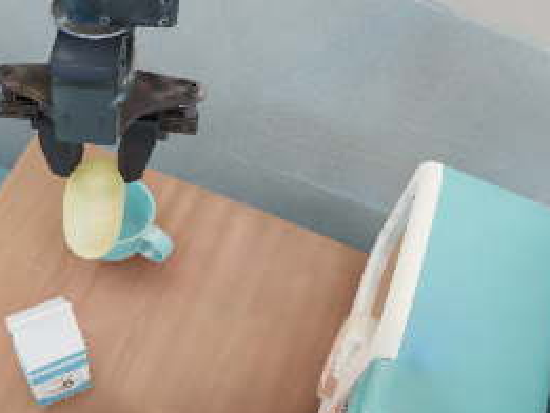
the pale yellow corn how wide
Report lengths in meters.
0.032

